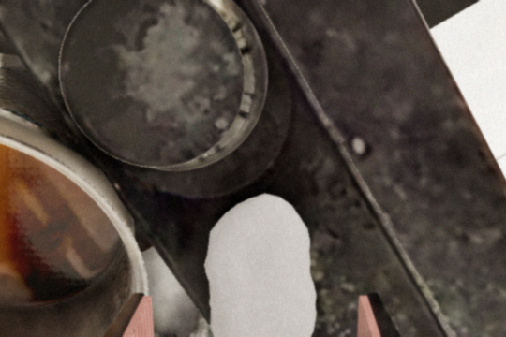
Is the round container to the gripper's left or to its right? left
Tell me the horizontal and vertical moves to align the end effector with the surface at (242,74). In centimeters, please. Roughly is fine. 0 left; 9 up
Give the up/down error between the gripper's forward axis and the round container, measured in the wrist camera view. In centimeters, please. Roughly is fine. 8 up
